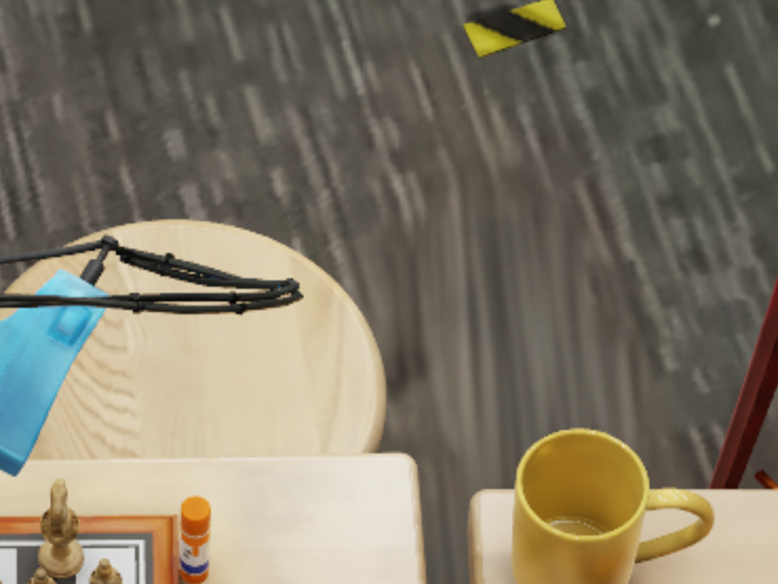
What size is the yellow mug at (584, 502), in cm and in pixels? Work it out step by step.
True span: about 10.7 cm
Endpoints: (540, 440), (632, 570)
Span in the image = sqrt((632 - 540)^2 + (570 - 440)^2) = 159 px
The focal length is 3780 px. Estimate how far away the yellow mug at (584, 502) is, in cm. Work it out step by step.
Depth = focal length * true span / span in the image = 3780 * 10.7 / 159 = 254.4 cm
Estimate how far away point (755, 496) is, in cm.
256.7
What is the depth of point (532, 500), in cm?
252.1
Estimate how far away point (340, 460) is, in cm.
259.1
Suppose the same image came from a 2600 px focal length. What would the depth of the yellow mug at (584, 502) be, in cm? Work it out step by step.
Depth = focal length * true span / span in the image = 2600 * 10.7 / 159 = 175.0 cm
